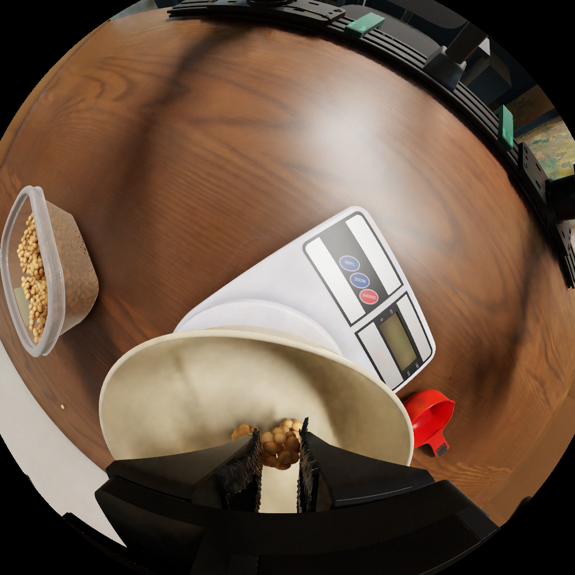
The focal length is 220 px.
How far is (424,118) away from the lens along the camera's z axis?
0.160m

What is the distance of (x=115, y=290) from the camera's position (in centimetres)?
17.2

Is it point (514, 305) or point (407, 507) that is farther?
point (514, 305)

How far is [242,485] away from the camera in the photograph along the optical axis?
0.048m

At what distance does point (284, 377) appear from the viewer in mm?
136

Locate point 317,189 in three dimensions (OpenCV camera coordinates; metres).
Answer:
(0.024, -0.079, 0.167)

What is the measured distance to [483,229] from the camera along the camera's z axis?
0.170 meters

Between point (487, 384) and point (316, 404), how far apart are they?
24.8cm

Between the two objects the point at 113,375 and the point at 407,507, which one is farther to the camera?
the point at 113,375

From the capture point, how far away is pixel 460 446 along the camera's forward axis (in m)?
0.194

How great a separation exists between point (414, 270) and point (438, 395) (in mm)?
119

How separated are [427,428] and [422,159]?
0.278m

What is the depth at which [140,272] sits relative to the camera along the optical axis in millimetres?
171

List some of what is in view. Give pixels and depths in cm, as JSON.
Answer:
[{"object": "red scoop", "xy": [428, 428], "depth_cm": 17.1}]

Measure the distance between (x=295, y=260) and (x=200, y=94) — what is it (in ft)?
0.681

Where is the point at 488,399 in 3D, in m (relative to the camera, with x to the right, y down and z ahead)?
(0.277, 0.154, 0.188)

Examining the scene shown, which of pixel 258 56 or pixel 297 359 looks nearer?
pixel 297 359

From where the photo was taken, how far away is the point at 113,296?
17.2 centimetres
